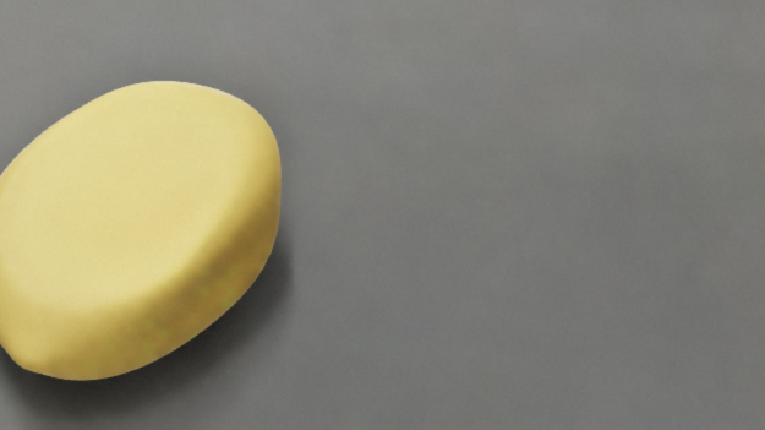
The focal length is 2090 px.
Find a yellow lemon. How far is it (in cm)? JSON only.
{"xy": [55, 290], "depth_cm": 42.8}
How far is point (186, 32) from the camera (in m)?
0.527
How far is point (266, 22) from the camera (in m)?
0.537
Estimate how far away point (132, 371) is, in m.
0.461
